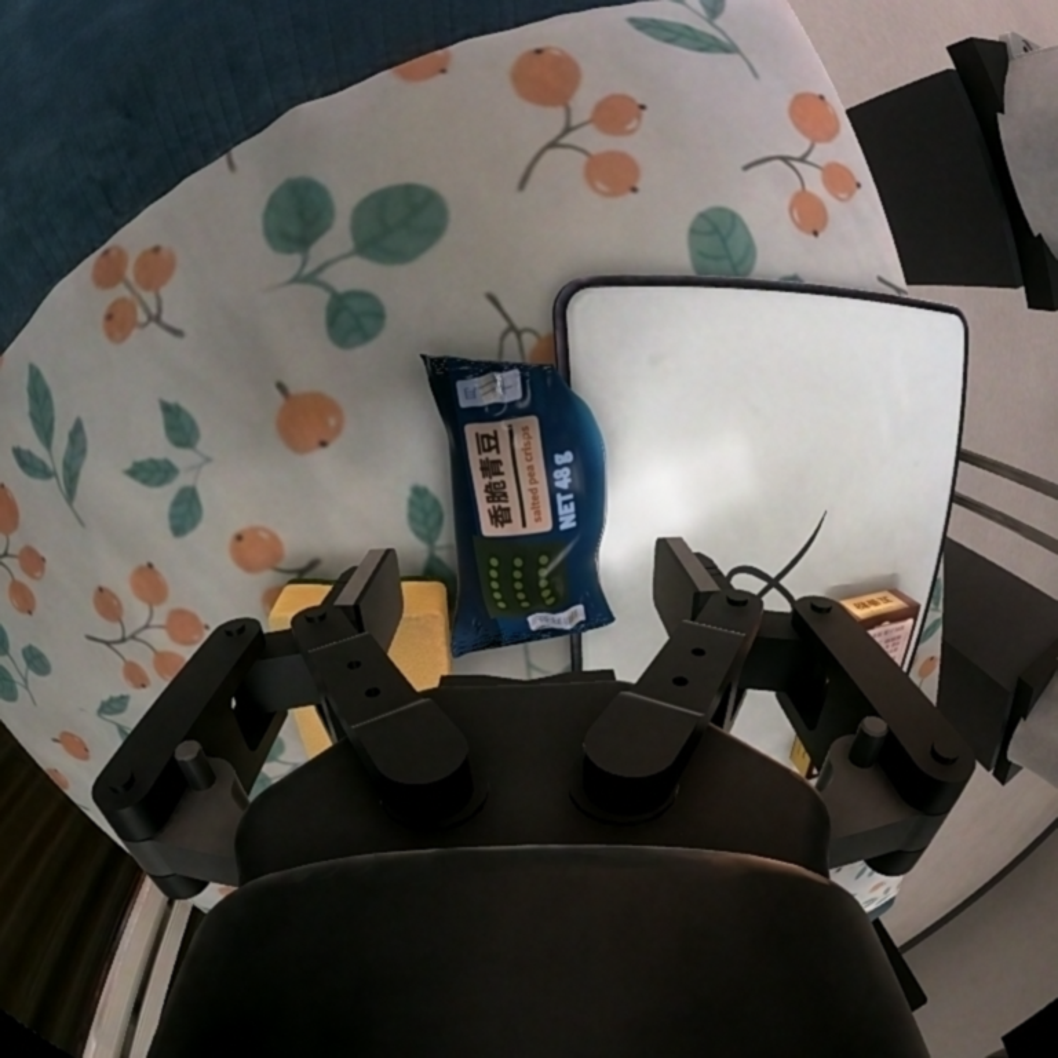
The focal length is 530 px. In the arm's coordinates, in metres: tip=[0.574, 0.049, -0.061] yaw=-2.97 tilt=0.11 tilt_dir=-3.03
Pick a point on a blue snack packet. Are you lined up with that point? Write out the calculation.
Blue snack packet: pixel (550, 542)
Going straight down, the gripper lands at: (516, 534)
Offset right in the picture: about 0.011 m
Offset up in the picture: about -0.002 m
Picture right, in the arm's axes = (cos(yaw), sin(yaw)) = (cos(-2.97), sin(-2.97)) = (-0.985, -0.171)
Picture up, in the arm's axes = (-sin(yaw), cos(yaw)) = (0.171, -0.985)
Move = offset right * picture right + offset up * picture up = 0.011 * (-0.985, -0.171) + (-0.002) * (0.171, -0.985) = (-0.011, 0.000) m
New position = tip + move = (0.574, 0.049) + (-0.011, 0.000) = (0.563, 0.049) m
Distance to move = sqrt((-0.011)^2 + 0.000^2) = 0.011 m
Lined up (within 0.02 m)? 0.011 < 0.02, so yes
